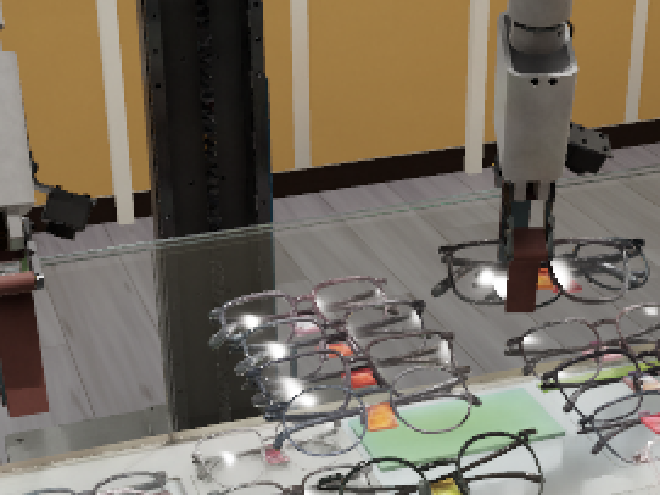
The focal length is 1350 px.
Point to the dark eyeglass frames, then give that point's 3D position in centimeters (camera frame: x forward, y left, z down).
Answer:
(442, 393), at (89.6, -7.4, 9.7)

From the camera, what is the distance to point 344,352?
97.2 cm

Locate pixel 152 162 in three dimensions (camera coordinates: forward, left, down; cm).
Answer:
(159.4, 21.0, -10.1)

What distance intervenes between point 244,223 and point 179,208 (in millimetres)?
88

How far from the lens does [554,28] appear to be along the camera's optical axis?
0.865m

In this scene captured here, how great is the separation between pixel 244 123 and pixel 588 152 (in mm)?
768

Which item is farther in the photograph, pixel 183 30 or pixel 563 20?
pixel 183 30

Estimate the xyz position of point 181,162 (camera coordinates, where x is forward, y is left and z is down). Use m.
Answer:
(1.625, 0.179, -0.103)

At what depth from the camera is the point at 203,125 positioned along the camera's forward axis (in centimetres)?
159.3

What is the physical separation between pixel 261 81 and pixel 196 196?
16.8cm

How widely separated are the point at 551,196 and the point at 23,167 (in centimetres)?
37.0

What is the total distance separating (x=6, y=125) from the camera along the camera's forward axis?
0.700m

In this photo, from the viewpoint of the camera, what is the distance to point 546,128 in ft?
2.862

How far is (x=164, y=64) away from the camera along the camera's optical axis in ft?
5.157

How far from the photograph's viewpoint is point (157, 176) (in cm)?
159.1

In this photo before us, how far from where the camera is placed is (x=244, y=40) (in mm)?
1576

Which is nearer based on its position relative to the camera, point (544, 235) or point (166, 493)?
point (166, 493)

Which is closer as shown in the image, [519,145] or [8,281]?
[8,281]
